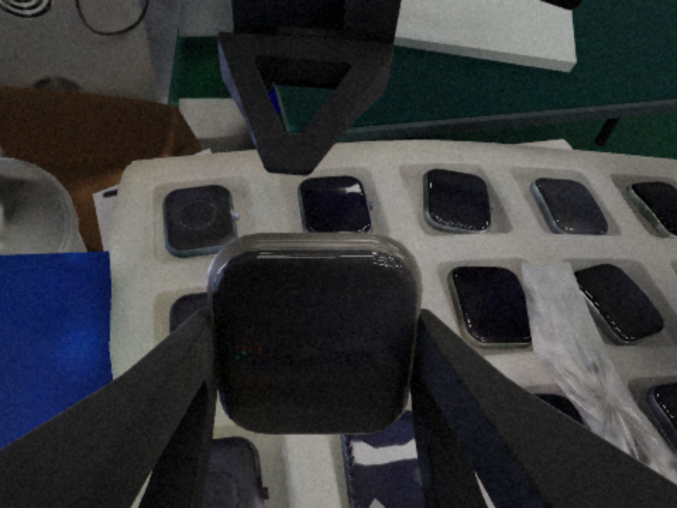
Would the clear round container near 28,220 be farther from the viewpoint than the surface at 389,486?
Yes.
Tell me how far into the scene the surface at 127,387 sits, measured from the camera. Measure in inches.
Around 3.0 in.
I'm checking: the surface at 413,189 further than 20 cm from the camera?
Yes.
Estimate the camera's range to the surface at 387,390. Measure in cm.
Around 11.6 cm.
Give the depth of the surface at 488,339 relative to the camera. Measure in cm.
Around 28.9 cm.
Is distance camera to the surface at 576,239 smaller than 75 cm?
Yes.
